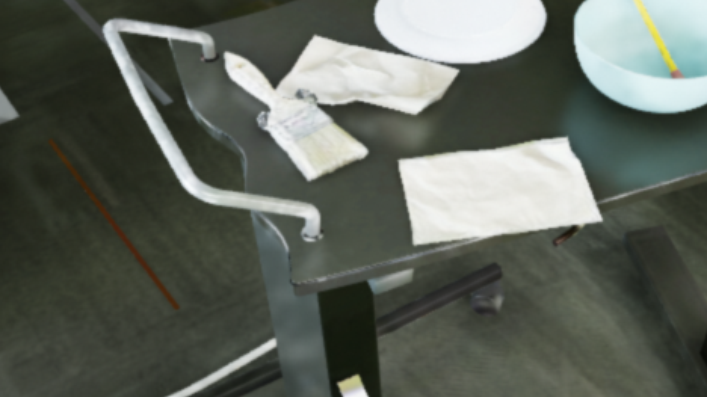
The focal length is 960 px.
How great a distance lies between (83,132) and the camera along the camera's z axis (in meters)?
2.040

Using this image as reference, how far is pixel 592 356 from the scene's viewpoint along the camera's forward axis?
1.548 meters

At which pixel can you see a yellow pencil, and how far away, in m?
(642, 9), 0.948 m

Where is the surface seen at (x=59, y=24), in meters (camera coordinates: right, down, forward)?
(-0.700, -0.417, 2.342)

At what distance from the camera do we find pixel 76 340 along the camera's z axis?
1641 mm

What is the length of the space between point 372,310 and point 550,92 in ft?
0.919

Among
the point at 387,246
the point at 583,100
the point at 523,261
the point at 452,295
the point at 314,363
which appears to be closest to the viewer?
the point at 387,246

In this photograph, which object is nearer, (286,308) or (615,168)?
(615,168)

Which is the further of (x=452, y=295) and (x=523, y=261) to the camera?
(x=523, y=261)

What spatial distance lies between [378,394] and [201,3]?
1566mm

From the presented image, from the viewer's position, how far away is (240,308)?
65.70 inches

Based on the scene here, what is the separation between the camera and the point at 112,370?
159.2cm

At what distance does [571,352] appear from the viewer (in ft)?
5.110

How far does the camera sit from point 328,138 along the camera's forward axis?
2.936 ft

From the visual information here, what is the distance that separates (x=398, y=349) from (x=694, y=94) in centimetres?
84.0

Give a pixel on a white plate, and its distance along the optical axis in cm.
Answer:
[414, 24], 102.6 cm

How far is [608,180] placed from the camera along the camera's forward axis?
2.785 ft

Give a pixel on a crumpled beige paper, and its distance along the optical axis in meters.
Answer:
(367,74), 0.968 meters

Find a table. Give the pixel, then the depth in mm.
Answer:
(334,384), 982 mm

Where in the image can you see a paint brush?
(301, 138)

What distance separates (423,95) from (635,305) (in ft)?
2.755

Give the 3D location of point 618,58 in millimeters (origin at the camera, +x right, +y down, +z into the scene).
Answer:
(276, -146, 972)

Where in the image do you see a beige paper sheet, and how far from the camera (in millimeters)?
[444,195], 843 millimeters
